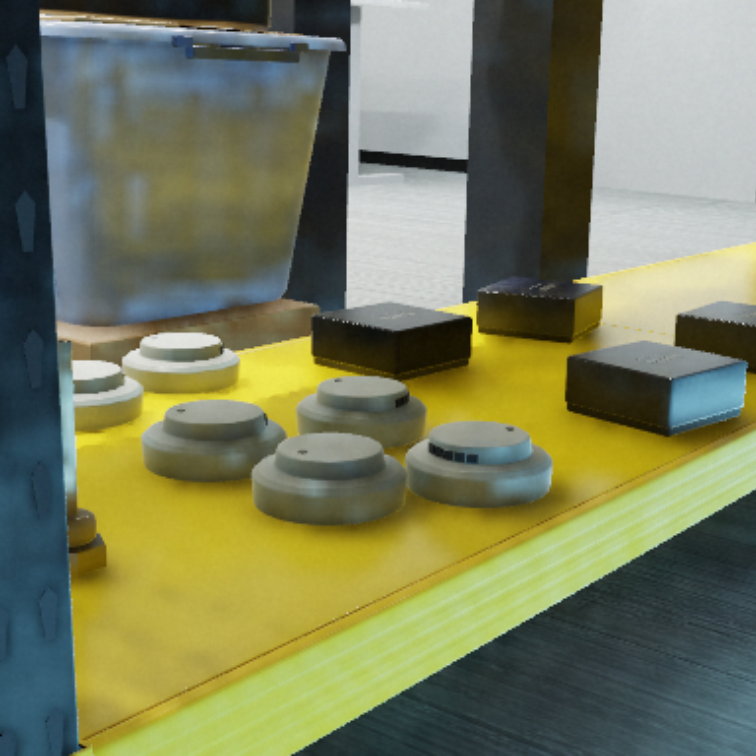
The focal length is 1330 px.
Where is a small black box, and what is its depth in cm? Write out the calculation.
Position in the image: (636, 375)
Edges: (567, 370), (742, 405)
Size in the image = sqrt((742 - 567)^2 + (405 - 370)^2) = 178 px
True size ≈ 14.6 cm
Distance = focal length * true size / size in the image = 1330 * 14.6 / 178 = 109.1 cm
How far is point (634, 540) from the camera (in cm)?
90.8
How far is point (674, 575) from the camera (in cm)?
135.6
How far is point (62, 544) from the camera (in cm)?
50.7
